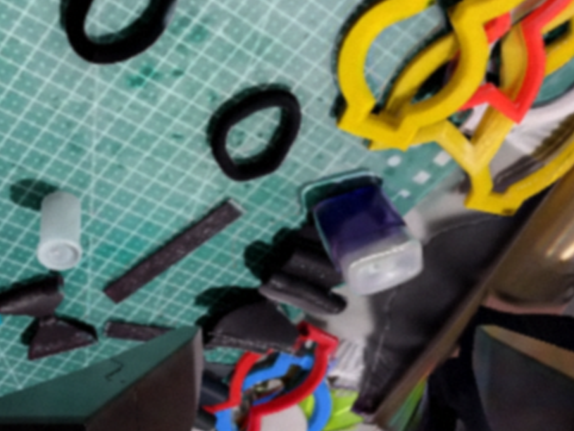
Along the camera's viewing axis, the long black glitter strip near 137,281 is 39.2 cm out.
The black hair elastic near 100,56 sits 30.0 cm from the camera.
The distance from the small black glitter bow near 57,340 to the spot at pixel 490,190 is 21.5 cm.
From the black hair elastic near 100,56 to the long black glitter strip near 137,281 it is 12.7 cm.
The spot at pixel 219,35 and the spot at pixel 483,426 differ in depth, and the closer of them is the spot at pixel 219,35.
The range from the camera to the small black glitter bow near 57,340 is 40.1 cm.
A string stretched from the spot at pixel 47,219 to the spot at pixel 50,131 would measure 3.6 cm.
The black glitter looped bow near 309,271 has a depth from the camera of 39.5 cm.
